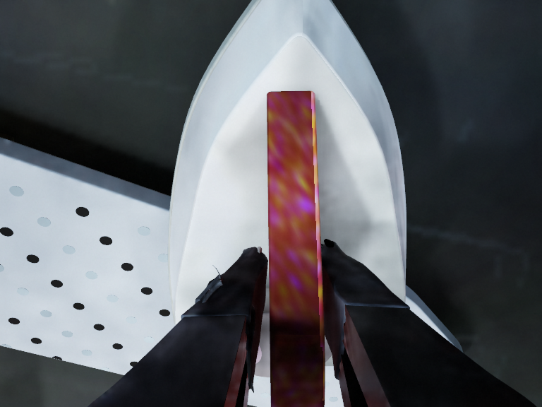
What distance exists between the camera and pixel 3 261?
8.52 inches

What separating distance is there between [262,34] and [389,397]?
75mm

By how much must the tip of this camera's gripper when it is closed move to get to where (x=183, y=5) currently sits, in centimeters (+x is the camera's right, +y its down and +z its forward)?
(-3.3, -7.6, 5.4)

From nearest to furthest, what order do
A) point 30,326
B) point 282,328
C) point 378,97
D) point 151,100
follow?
point 282,328, point 378,97, point 151,100, point 30,326

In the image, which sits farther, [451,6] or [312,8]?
[451,6]

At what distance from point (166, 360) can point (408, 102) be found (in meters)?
0.15

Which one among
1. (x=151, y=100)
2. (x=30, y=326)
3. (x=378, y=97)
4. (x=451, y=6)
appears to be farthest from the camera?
(x=30, y=326)

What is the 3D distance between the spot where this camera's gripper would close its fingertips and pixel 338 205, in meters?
0.02

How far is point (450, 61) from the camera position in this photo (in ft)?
0.64

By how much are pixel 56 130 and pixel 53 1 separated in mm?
51

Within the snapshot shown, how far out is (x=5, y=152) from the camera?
185mm

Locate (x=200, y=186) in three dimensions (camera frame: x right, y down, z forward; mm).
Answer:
(-17, -4, 129)

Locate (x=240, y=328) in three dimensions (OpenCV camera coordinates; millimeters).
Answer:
(-5, 22, 96)

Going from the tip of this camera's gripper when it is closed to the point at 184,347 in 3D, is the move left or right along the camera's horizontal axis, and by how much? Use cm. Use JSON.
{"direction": "left", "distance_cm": 1.9}

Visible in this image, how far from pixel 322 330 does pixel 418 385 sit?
24mm

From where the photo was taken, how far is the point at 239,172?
4.98 inches

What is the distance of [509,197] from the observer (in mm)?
238

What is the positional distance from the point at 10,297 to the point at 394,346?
0.19 meters

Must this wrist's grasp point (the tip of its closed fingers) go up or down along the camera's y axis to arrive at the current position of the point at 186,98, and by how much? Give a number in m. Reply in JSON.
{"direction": "up", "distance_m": 0.049}

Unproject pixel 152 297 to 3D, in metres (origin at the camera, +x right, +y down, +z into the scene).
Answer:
(-0.050, 0.040, 0.233)

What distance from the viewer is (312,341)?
9.9 centimetres

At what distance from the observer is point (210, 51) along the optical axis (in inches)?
7.53

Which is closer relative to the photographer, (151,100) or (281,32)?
(281,32)

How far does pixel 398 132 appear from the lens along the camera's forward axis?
215 mm

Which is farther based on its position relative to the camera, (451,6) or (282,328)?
(451,6)

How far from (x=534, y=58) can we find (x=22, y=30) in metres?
0.18

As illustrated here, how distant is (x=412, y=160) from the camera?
0.22 metres
